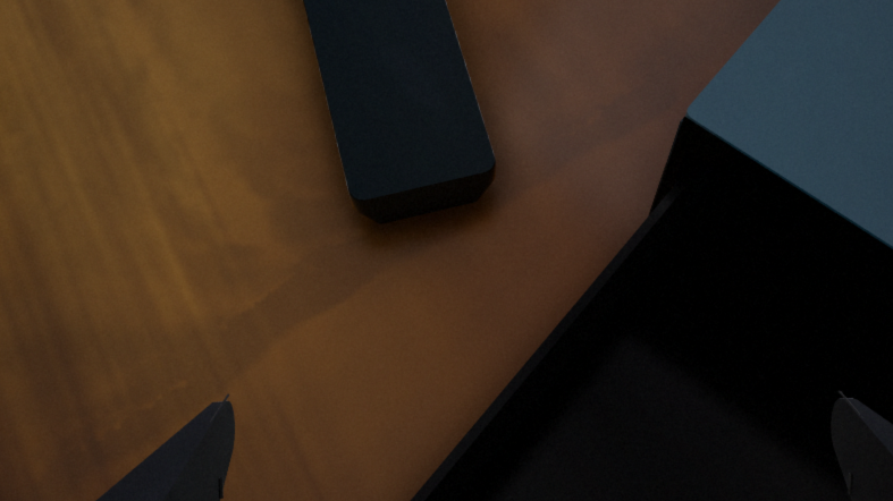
Operator: Which way, up or down in the wrist camera picture, should the jaws move so they point straight at the spot at (788,455)?
Robot: down
Operator: I'd like to know the vertical offset, gripper frame, from my fingers' line to the black remote control. Use inches.
Robot: 0.4 up
Operator: Is the black remote control on the gripper's right or left side?
Robot: left
Operator: How far does the hand have to reach forward to get level with the black remote control? Use inches. Number only.
Robot: 5.2
Operator: Where's the spot at (788,455) relative to the claw, left or right?
Robot: right
